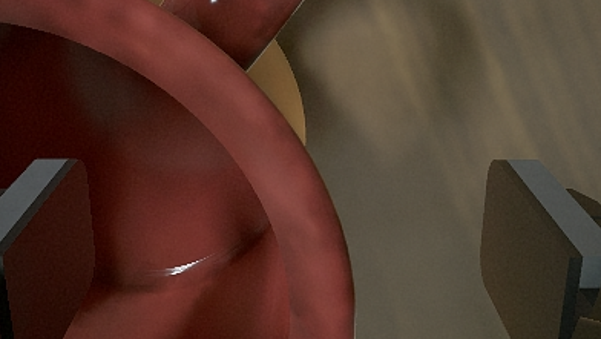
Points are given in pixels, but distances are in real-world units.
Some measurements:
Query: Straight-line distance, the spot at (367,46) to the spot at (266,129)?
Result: 8.4 centimeters
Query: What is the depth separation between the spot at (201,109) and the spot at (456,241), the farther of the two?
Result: 9.2 centimeters
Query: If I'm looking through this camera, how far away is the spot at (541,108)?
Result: 17.0 centimeters
